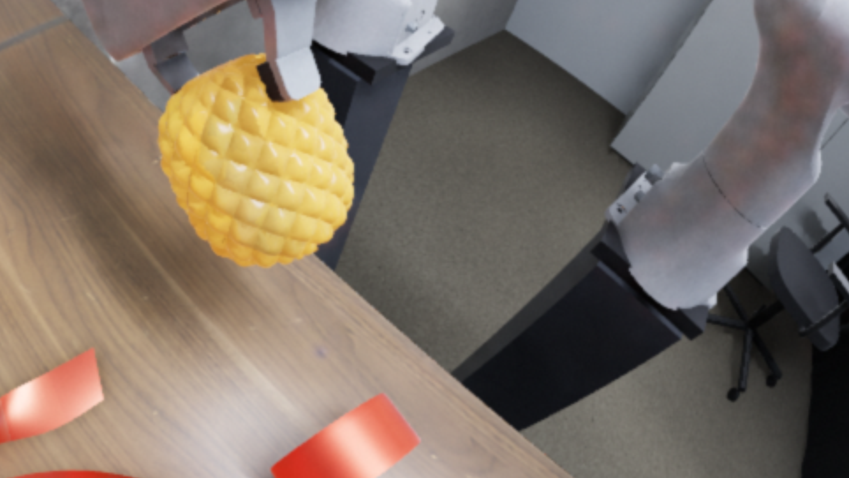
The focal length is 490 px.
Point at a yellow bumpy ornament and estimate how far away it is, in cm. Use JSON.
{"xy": [228, 170], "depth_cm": 18.8}
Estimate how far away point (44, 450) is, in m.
0.265
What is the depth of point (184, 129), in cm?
18.9
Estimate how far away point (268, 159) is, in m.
0.189
